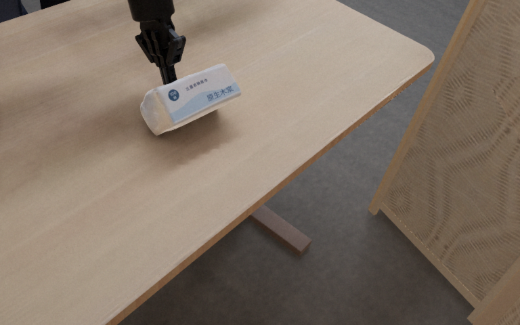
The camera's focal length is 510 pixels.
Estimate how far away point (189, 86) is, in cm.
87.0
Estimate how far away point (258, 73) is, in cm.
110.7
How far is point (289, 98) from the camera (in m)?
1.063
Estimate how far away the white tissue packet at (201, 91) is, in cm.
90.2
